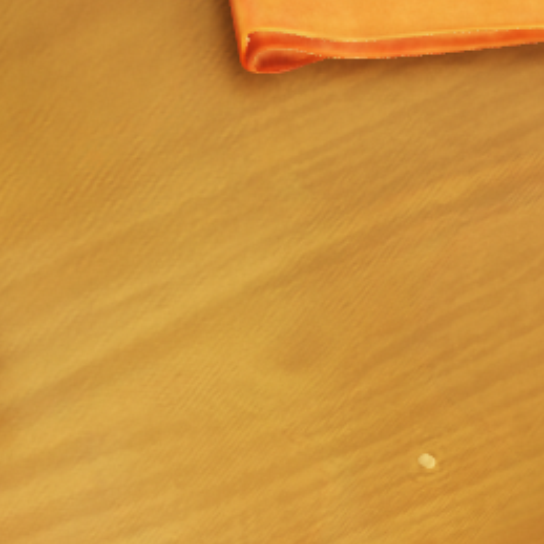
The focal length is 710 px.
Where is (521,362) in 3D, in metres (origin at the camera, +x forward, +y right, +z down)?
(0.218, 0.070, 0.028)

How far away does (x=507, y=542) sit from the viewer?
0.215 m

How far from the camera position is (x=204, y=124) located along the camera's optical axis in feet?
0.684

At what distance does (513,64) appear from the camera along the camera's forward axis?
0.725ft

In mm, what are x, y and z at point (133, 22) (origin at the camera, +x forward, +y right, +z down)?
(207, -41, -69)

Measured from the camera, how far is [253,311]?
0.208 m

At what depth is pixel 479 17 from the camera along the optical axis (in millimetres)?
212

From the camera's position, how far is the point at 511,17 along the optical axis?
213 millimetres

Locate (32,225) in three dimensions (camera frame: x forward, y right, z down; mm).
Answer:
(200, -70, -13)

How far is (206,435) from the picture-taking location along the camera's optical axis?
204mm

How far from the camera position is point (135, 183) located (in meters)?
0.205

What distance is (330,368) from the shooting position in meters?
0.210
